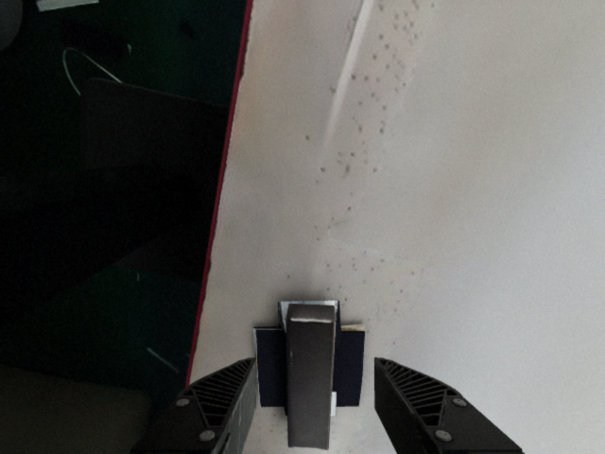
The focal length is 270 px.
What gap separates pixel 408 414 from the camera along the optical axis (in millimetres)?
99

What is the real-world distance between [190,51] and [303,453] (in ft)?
3.806

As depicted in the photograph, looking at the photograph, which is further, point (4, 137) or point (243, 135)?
point (4, 137)

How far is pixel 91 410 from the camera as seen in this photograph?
1.382m

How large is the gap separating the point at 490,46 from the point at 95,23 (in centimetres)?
126.1

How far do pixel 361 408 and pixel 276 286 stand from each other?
0.559 feet

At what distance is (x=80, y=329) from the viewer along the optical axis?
1280mm

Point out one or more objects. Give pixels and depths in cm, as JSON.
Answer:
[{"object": "black rectangular bar", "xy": [310, 426], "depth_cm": 26.3}]

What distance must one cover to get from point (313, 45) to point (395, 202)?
0.451 ft

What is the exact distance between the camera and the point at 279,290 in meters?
0.257

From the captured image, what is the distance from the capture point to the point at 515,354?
0.901 feet

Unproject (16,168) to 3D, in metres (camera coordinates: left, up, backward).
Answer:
(1.129, 0.229, -1.078)

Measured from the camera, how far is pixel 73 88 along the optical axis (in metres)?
0.997

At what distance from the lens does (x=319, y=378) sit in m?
0.243

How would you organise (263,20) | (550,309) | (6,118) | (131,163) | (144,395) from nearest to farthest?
(263,20) → (550,309) → (131,163) → (6,118) → (144,395)

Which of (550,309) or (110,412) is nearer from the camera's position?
(550,309)

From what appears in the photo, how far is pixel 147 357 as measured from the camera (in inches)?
51.95

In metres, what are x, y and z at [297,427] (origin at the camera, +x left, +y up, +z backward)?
(0.005, -0.195, -0.265)
